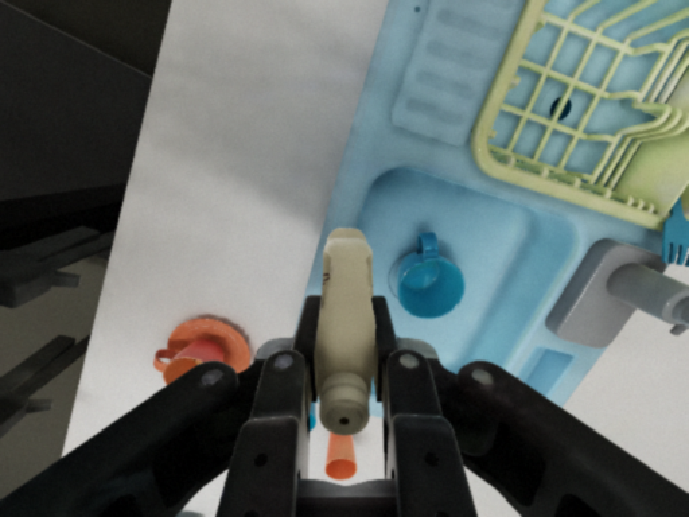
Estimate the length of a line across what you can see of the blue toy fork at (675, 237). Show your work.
True size ≈ 4.6 cm
Endpoints: (675, 200), (675, 265)
Size in pixels = 265 - 200 = 65 px
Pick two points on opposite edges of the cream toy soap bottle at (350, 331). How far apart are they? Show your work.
True size ≈ 1.9 cm
Endpoints: (317, 331), (375, 331)
Size in pixels = 375 - 317 = 58 px
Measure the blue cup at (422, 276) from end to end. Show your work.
True size ≈ 6.4 cm
Endpoints: (407, 254), (448, 313)
Size in pixels = sqrt((448 - 407)^2 + (313 - 254)^2) = 72 px
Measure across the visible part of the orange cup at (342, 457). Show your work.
True size ≈ 3.7 cm
Endpoints: (327, 455), (356, 459)
Size in pixels = sqrt((356 - 327)^2 + (459 - 455)^2) = 29 px
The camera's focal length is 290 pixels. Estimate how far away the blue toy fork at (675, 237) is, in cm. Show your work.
Distance from the camera = focal length * true size / size in pixels = 290 * 4.6 / 65 = 20.5 cm
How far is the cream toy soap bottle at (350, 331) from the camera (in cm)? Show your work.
Distance from the camera = focal length * true size / size in pixels = 290 * 1.9 / 58 = 9.5 cm
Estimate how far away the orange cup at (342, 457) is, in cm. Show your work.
Distance from the camera = focal length * true size / size in pixels = 290 * 3.7 / 29 = 37.0 cm
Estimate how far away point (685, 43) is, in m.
0.202
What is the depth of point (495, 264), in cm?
28.9
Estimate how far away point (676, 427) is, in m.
0.425
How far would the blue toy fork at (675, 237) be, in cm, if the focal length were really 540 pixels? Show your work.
Distance from the camera = focal length * true size / size in pixels = 540 * 4.6 / 65 = 38.2 cm
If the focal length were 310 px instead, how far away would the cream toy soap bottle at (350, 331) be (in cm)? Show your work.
Distance from the camera = focal length * true size / size in pixels = 310 * 1.9 / 58 = 10.2 cm
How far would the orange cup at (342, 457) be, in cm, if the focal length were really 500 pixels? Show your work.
Distance from the camera = focal length * true size / size in pixels = 500 * 3.7 / 29 = 63.8 cm
